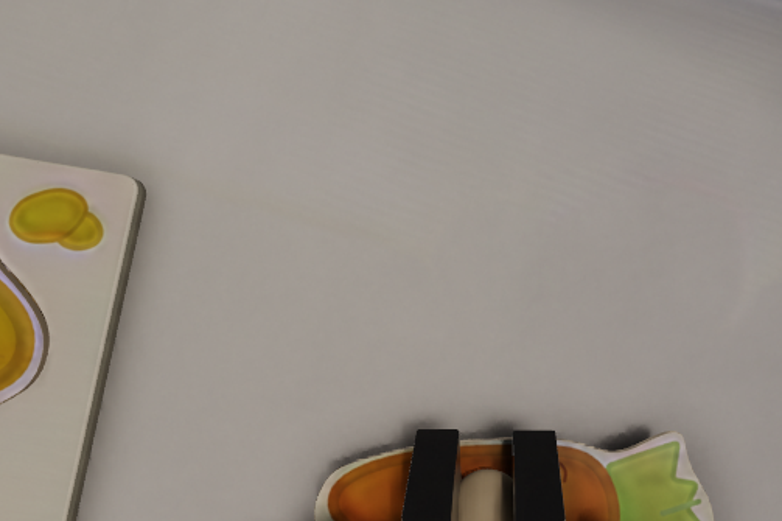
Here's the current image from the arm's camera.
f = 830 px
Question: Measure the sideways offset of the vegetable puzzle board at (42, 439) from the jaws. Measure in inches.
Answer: 3.6 in left.

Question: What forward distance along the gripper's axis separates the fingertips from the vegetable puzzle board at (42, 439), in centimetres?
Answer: 1.7 cm.

